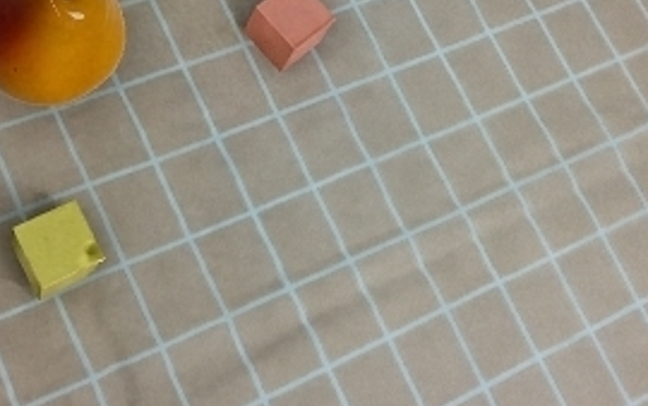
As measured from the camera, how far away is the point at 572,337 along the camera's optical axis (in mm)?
646

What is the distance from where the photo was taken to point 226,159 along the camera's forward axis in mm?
617

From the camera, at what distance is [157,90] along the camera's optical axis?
2.024 ft

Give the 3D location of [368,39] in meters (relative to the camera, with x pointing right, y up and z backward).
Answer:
(0.027, 0.101, -0.663)

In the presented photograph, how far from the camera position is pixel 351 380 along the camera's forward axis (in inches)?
23.66

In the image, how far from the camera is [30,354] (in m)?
0.556

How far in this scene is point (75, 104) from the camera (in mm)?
601

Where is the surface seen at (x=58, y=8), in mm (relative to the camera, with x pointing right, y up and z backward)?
(-130, 95, -521)

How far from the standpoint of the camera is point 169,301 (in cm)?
58.3

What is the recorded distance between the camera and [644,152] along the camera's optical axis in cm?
69.7

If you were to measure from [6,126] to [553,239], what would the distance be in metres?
0.326
